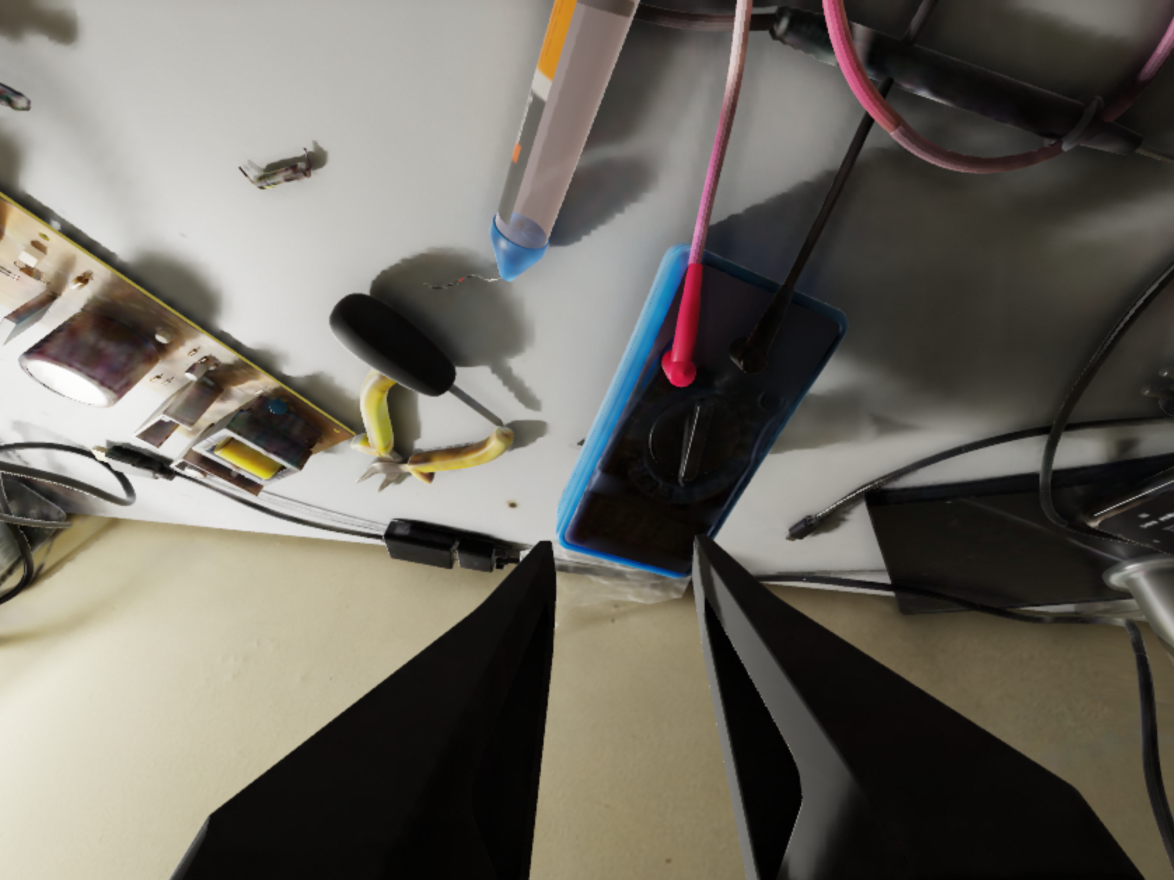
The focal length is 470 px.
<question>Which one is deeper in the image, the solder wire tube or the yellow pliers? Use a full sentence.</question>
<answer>Out of the yellow pliers and the solder wire tube, the one further from the camera is the yellow pliers.</answer>
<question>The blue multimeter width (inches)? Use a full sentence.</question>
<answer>The breadth of the blue multimeter is about 2.6 inches.</answer>
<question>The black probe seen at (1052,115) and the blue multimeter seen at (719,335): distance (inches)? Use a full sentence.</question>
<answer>The straight-line distance between the black probe seen at (1052,115) and the blue multimeter seen at (719,335) is 3.9 inches.</answer>
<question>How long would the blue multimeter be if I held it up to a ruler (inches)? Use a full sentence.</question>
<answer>At full length, the blue multimeter measures close to 4.8 inches.</answer>
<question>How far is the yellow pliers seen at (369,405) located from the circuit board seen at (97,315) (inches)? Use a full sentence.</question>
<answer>Measured in 3D, the distance from the yellow pliers seen at (369,405) to the circuit board seen at (97,315) is 4.7 inches.</answer>
